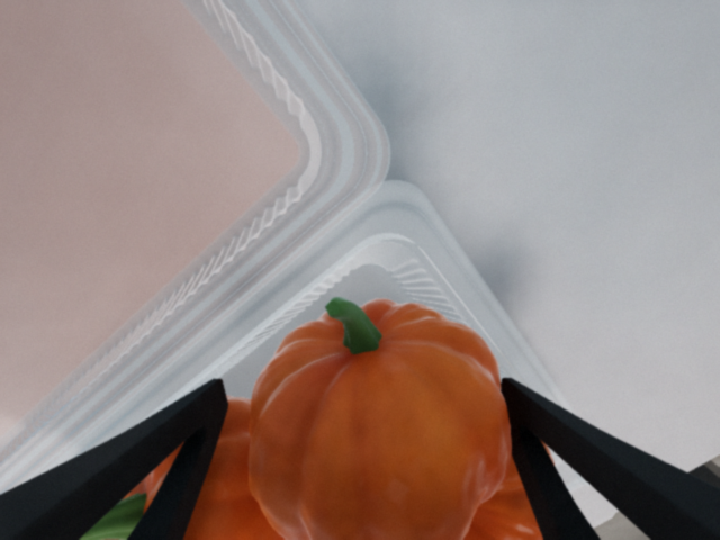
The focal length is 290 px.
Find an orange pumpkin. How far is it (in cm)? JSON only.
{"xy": [412, 396], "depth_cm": 7.2}
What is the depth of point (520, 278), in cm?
14.8
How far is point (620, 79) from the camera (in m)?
0.114
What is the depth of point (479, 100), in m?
0.112
